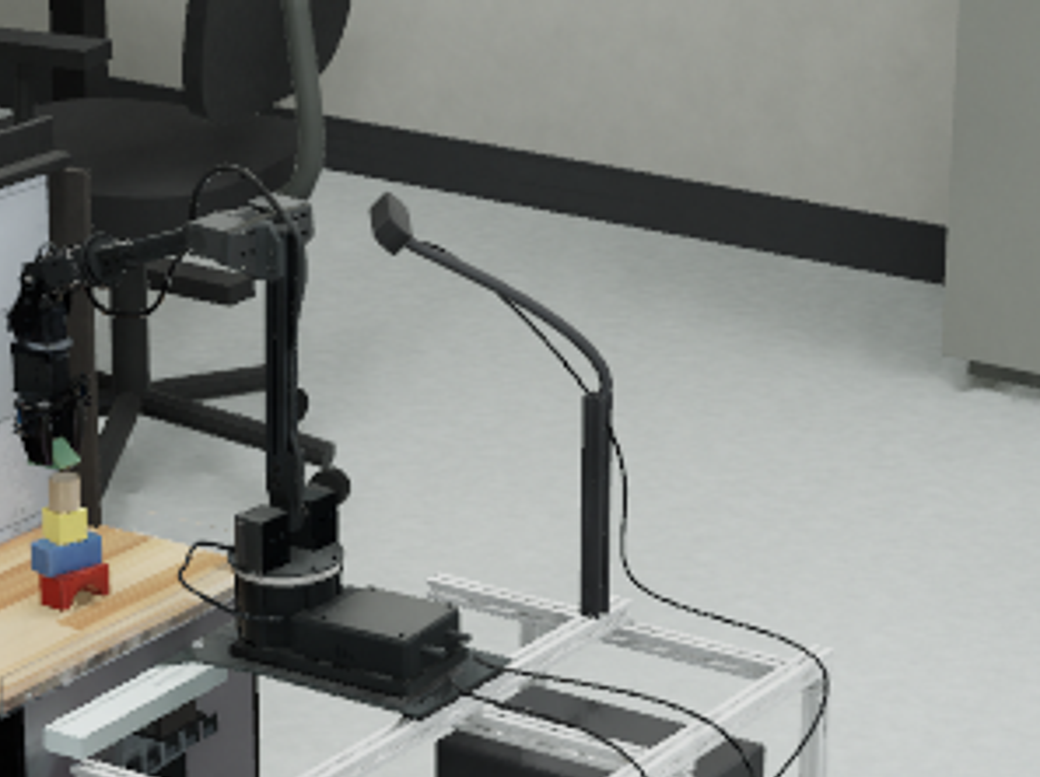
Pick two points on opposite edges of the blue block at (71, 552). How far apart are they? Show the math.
Physical span ≈ 6.5 cm
Edge pixels: (31, 561), (101, 547)
Span in the image = √((101 - 31)² + (561 - 547)²) = 71 px
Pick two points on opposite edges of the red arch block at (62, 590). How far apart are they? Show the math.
Physical span ≈ 6.5 cm
Edge pixels: (38, 595), (108, 582)
Span in the image = √((108 - 38)² + (595 - 582)²) = 71 px
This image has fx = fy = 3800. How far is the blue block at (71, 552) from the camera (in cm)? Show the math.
Depth = focal length × physical span / span in the image = 3800 × 6.5 / 71 = 347.9 cm
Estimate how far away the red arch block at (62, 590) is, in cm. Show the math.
Depth = focal length × physical span / span in the image = 3800 × 6.5 / 71 = 347.9 cm
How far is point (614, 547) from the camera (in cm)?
514.9
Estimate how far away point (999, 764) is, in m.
4.50
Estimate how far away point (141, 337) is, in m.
5.30
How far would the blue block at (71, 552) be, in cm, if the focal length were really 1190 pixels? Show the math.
Depth = focal length × physical span / span in the image = 1190 × 6.5 / 71 = 108.9 cm
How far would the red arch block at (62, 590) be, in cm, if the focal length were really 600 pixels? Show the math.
Depth = focal length × physical span / span in the image = 600 × 6.5 / 71 = 54.9 cm
